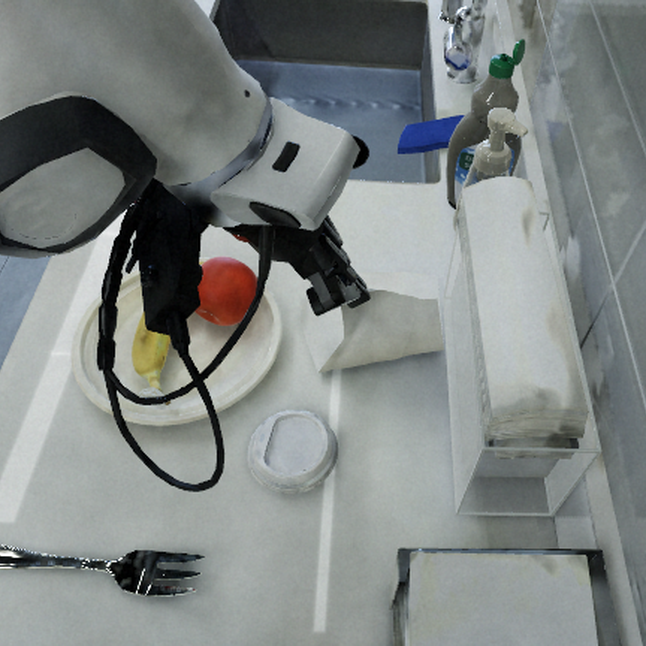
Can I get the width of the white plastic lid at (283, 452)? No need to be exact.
Approx. 9 centimeters.
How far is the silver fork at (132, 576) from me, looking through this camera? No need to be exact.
Approx. 55 centimeters.
